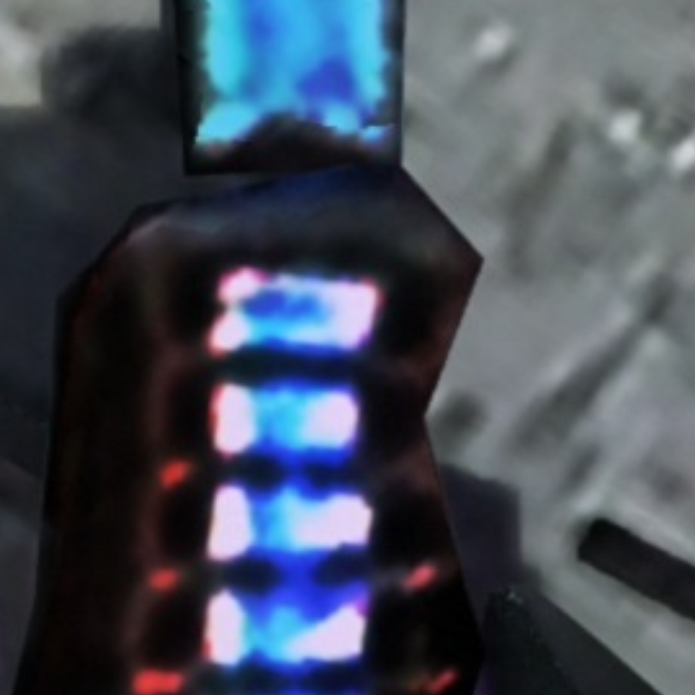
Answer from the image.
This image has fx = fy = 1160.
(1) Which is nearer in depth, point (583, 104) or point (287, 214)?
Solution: Point (287, 214).
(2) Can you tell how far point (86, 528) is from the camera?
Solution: 8.7cm.
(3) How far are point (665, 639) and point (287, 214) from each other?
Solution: 9.7cm.
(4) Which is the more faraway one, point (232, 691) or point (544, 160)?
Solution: Point (544, 160).
